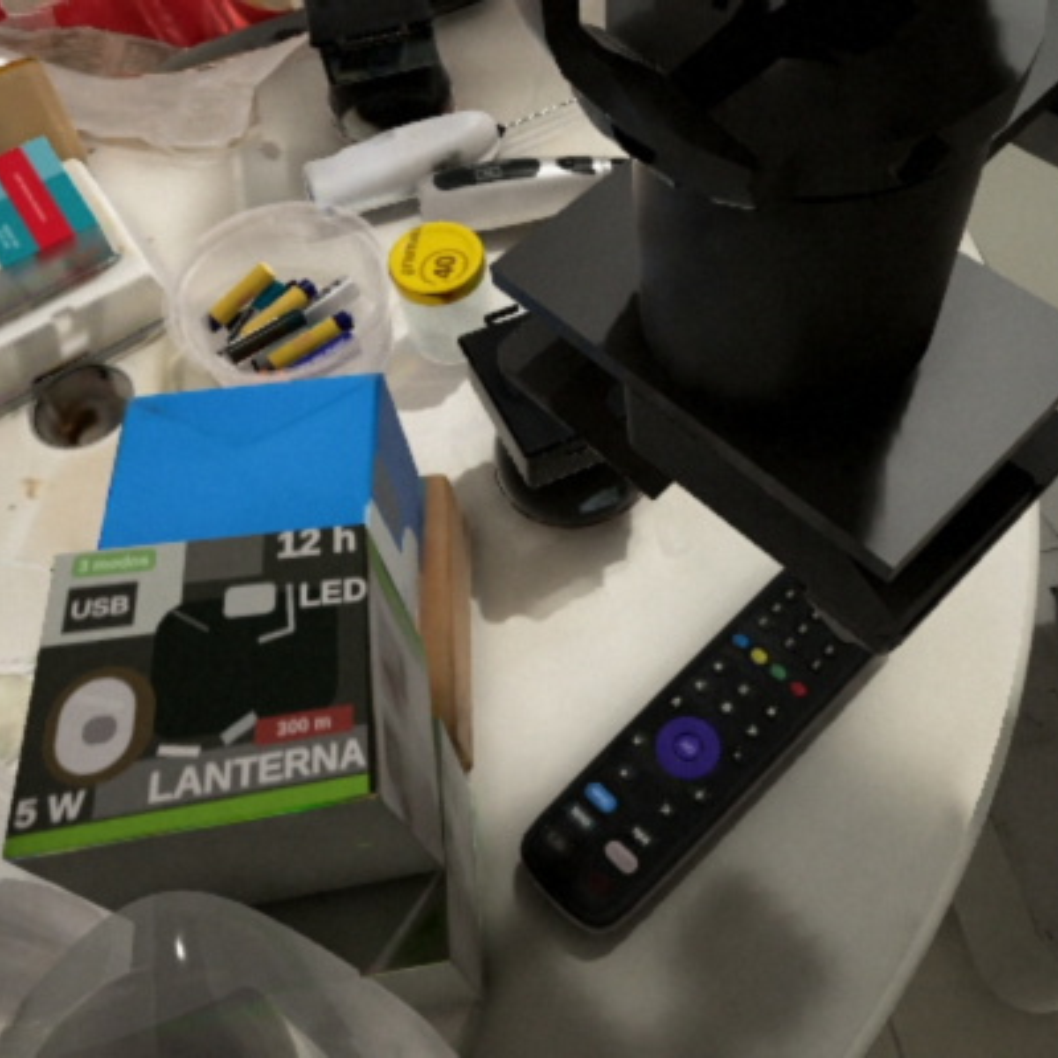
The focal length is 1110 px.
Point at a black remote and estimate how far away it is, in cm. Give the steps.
Pixel: (683, 802)
Edge pixels: (643, 706), (740, 803)
Span in pixels = sqrt((740 - 643)^2 + (803 - 706)^2) = 137 px
True span: about 5.0 cm
Distance = focal length * true span / span in pixels = 1110 * 5.0 / 137 = 40.5 cm
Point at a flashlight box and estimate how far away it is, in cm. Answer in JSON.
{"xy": [416, 929], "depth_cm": 32.1}
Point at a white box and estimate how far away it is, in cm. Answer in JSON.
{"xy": [9, 361], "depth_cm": 51.1}
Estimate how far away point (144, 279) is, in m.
0.52
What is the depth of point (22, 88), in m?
0.56
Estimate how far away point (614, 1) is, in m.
0.16
